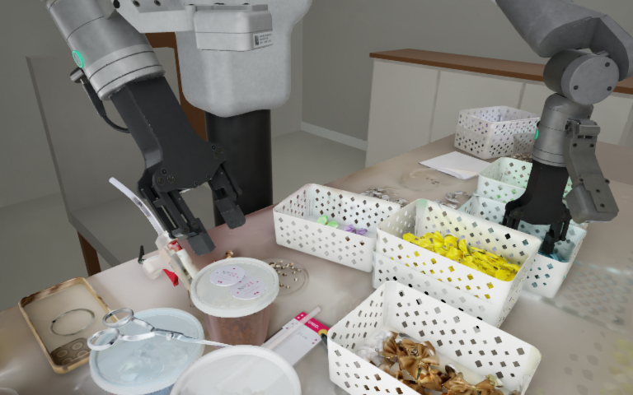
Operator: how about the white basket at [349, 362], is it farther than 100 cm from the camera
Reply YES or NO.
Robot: NO
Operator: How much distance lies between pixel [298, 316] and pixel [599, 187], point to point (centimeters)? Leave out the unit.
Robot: 39.6
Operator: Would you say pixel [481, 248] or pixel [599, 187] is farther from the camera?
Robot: pixel [481, 248]
